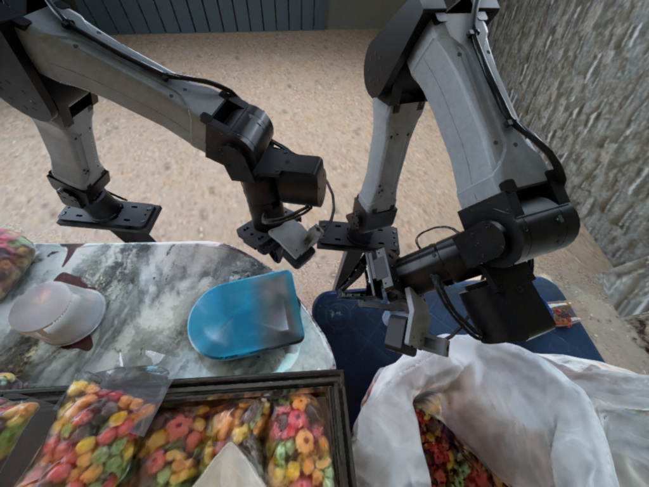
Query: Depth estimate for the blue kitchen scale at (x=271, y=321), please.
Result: 46.4 cm
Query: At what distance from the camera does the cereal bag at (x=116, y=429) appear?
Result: 22.1 cm
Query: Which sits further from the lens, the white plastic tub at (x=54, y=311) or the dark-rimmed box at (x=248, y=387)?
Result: the white plastic tub
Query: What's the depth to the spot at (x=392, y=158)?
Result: 39.1 cm
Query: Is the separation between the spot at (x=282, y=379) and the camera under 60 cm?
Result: yes
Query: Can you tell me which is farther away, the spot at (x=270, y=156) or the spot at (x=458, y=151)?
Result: the spot at (x=270, y=156)
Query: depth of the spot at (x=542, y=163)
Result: 21.6 cm
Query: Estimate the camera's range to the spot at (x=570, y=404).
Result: 35.1 cm
